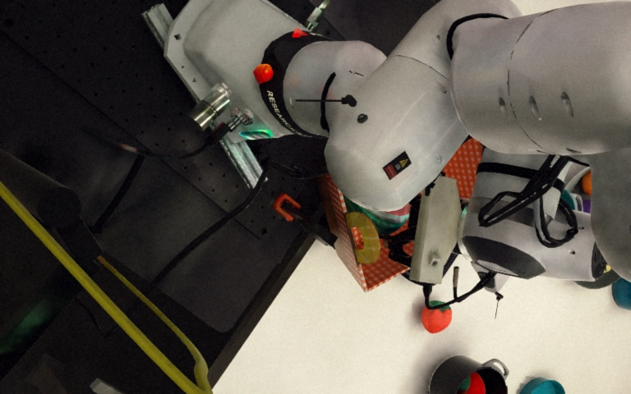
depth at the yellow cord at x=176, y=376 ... 48.6 centimetres
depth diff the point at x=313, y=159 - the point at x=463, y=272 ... -24.6 centimetres
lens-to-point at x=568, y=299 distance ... 153.8 centimetres
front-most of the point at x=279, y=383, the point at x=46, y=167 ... the point at x=46, y=167
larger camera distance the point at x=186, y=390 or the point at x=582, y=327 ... the point at x=582, y=327
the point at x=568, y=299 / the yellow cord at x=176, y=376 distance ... 120.5 centimetres
